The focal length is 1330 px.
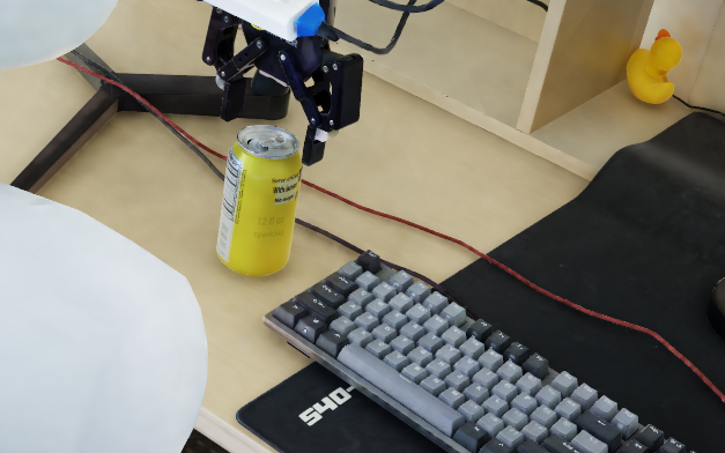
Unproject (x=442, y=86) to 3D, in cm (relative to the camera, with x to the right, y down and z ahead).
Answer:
(9.2, -16.1, 152.8)

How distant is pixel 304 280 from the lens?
3.907 ft

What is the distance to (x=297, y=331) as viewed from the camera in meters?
1.091

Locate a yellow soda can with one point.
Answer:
(245, 229)

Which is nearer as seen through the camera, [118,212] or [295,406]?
[295,406]

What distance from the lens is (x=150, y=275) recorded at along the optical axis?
44.6 cm

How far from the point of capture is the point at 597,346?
1175mm

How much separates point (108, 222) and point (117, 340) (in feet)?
2.648

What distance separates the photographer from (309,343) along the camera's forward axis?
3.546 feet

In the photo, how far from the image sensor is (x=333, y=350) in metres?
1.070

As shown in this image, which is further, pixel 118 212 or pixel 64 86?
pixel 64 86

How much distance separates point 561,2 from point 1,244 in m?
1.031

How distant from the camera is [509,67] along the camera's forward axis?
1.604 meters

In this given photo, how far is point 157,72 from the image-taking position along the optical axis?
147.7 centimetres

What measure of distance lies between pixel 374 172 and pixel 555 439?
0.442m

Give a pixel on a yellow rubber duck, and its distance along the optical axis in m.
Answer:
(651, 83), 1.573 m

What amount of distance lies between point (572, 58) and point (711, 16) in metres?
0.233

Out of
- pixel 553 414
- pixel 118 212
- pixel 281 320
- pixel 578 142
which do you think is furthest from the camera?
pixel 578 142

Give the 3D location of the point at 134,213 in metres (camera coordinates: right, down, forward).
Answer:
(-0.211, -0.012, 1.234)
